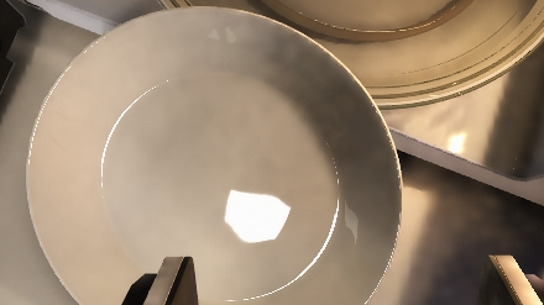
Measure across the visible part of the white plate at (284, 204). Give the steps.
Actual size ≈ 18.9 cm
Edge pixels: (40, 107), (390, 263)
Size in pixels = sqrt((390 - 40)^2 + (263 - 107)^2) = 383 px
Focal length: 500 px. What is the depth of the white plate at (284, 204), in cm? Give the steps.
Distance = focal length * actual size / size in pixels = 500 * 18.9 / 383 = 24.7 cm
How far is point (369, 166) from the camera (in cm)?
24.7
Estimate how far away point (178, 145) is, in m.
0.257
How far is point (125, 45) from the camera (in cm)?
23.5
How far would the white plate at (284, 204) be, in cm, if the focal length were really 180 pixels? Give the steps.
Distance = focal length * actual size / size in pixels = 180 * 18.9 / 383 = 8.9 cm
